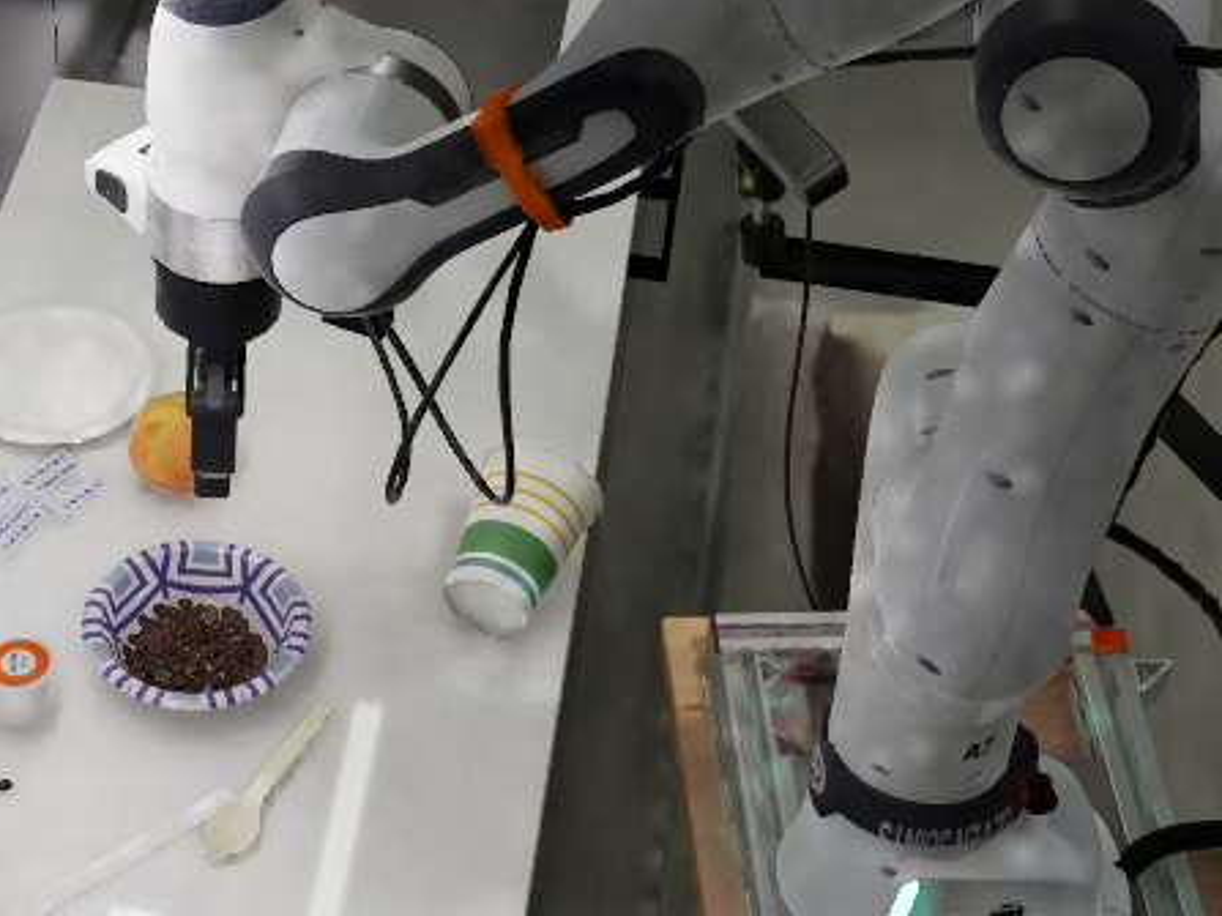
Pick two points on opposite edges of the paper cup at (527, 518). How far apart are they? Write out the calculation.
Physical size ≈ 13.4 cm
Edges: (459, 619), (570, 456)
Size in pixels = √((570 - 459)² + (619 - 456)²) = 197 px
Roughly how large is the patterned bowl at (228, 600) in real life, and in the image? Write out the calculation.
Physical size ≈ 15.1 cm
Edges: (82, 624), (311, 624)
Size in pixels = 311 - 82 = 229 px
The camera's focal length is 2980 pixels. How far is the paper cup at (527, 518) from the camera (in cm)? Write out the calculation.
Distance = focal length × physical size / size in pixels = 2980 × 13.4 / 197 = 202.7 cm
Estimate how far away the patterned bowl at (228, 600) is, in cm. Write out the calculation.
Distance = focal length × physical size / size in pixels = 2980 × 15.1 / 229 = 196.5 cm
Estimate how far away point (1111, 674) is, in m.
2.09
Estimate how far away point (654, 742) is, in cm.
308.3
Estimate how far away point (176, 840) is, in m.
1.88
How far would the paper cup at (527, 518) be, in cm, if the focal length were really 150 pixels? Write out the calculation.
Distance = focal length × physical size / size in pixels = 150 × 13.4 / 197 = 10.2 cm
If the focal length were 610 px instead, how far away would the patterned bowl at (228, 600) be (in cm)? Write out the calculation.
Distance = focal length × physical size / size in pixels = 610 × 15.1 / 229 = 40.2 cm
